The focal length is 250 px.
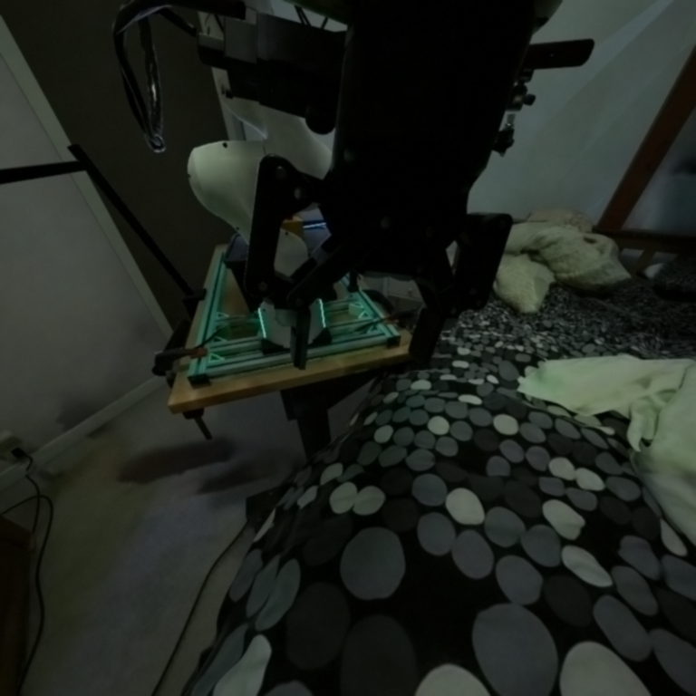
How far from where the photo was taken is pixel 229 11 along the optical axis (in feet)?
0.282

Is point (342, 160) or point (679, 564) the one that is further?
point (679, 564)

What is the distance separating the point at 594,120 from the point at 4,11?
219.8 cm

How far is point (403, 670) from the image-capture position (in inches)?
10.77

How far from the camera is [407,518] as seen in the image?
0.381m

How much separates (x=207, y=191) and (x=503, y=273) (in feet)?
3.143

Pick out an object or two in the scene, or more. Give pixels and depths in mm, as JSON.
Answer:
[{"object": "speckled pillow", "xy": [665, 272], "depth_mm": 877}, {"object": "cream bedding", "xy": [530, 276], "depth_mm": 866}]

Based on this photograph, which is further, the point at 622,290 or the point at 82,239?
the point at 82,239

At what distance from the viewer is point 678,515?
1.231ft

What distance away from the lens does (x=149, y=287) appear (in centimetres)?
147.2

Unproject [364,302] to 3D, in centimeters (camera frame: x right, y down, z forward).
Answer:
(5.4, -14.7, 82.0)

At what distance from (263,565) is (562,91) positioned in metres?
1.858

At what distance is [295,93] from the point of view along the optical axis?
6.09 inches

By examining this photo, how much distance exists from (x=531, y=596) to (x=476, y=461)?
0.173 metres

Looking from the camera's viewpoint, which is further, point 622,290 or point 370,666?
point 622,290

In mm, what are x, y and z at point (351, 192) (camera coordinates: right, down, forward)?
(1, -71, 117)

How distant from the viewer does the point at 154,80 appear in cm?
25.8

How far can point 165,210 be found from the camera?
1445 mm
